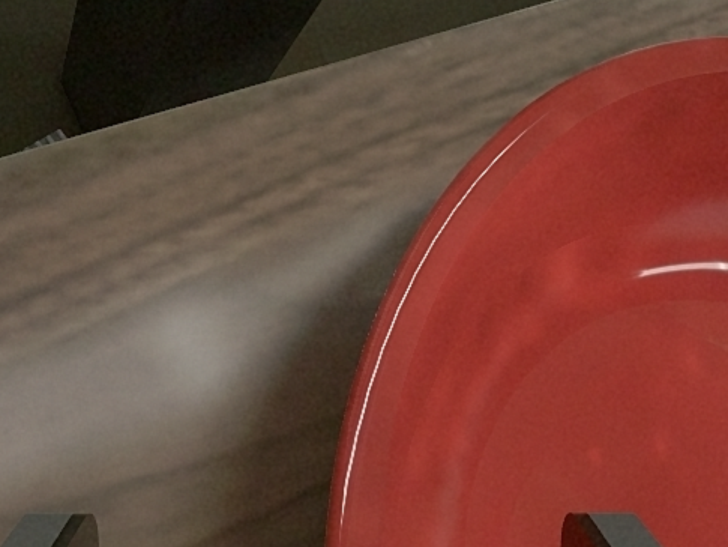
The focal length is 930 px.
Pick the farther one: point x=0, y=484 or point x=338, y=211.
point x=338, y=211
What's the distance to point x=197, y=435 from the camera position, in m? Digits only.
0.14
How far away from the viewer does point x=15, y=412 sit, in m? Digits only.
0.13
Could you check if point x=179, y=302 is closer to the camera than 0.07 m?
no
What's the distance from my viewpoint to point x=409, y=421, in m? Digits only.
0.14
How far off is point x=619, y=135 from whoever took this picture, in m? Digits only.
0.15
What is the distance between point x=619, y=135 and point x=179, y=302, measured point to point, in m? Digits only.
0.07
Distance of point x=0, y=484 relative to point x=197, y=435, in m? Digits only.
0.03
